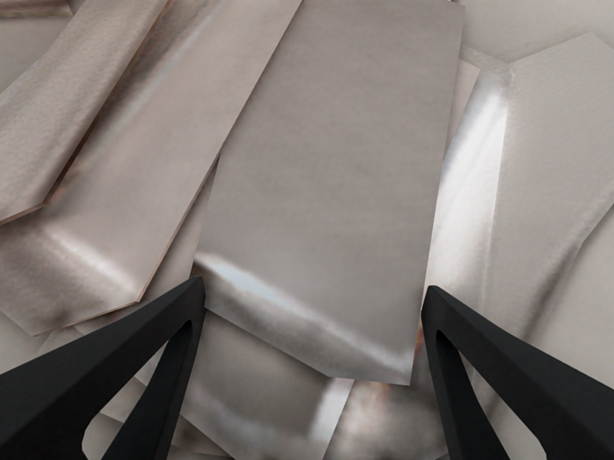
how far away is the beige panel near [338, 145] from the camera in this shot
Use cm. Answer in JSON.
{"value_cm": 14.1}
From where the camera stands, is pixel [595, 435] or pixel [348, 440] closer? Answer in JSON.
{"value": "pixel [595, 435]"}
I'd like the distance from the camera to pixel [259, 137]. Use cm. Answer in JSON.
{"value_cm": 14.4}
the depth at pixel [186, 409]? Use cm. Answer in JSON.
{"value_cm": 11.1}
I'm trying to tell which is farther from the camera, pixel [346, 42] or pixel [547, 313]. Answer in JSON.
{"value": "pixel [346, 42]"}
